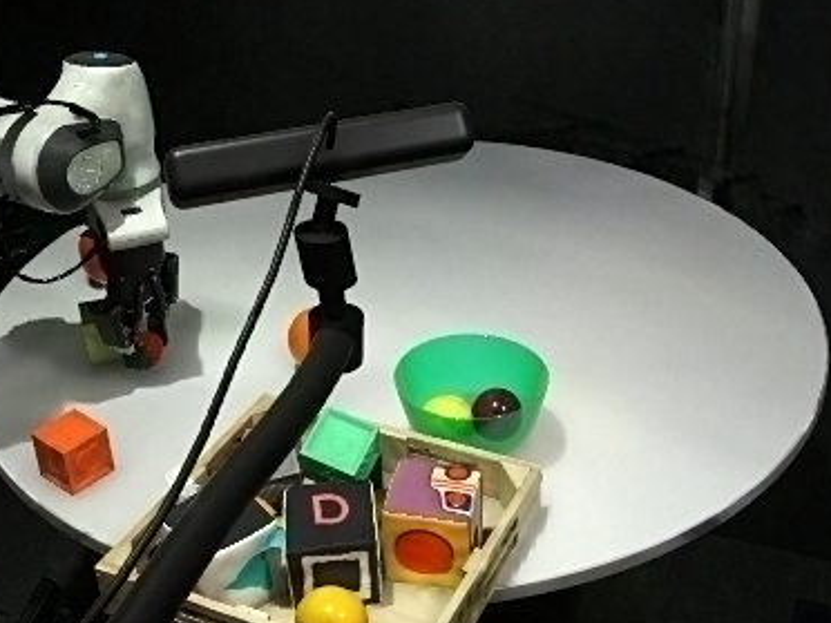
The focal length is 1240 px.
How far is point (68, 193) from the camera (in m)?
1.172
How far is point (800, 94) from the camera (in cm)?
174.8
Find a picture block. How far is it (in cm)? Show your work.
Position in the image: (447, 501)
Edge pixels: (425, 584), (439, 464)
Size in the image = √((439 - 425)² + (584 - 464)²) = 121 px
Real size ≈ 10.4 cm
Depth = focal length × real size / size in the image = 1240 × 10.4 / 121 = 106.6 cm
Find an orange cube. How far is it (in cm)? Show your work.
Position in the image: (77, 441)
Edge pixels: (55, 419), (92, 484)
Size in the image = √((92 - 55)² + (484 - 419)²) = 75 px
Real size ≈ 7.4 cm
Depth = focal length × real size / size in the image = 1240 × 7.4 / 75 = 122.3 cm
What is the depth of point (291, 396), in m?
0.639
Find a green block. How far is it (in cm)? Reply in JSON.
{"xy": [349, 458], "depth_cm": 109.4}
